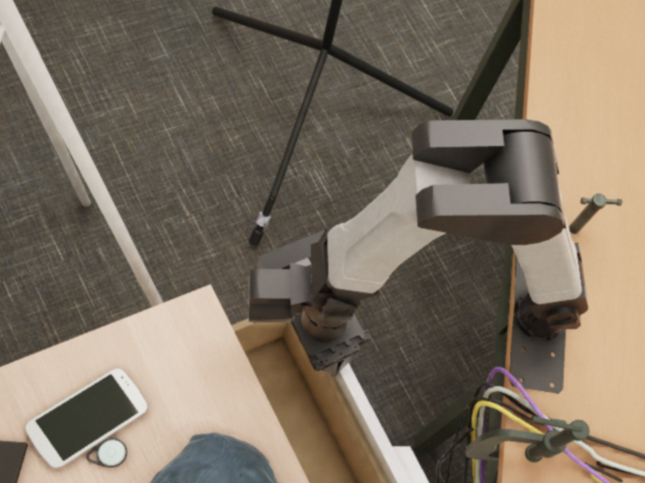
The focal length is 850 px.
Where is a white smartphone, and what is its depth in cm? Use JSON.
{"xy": [80, 415], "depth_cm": 99.6}
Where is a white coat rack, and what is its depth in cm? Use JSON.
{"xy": [53, 105], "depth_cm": 88.3}
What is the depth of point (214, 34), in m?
2.003
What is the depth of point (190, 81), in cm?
194.6
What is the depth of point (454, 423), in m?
1.537
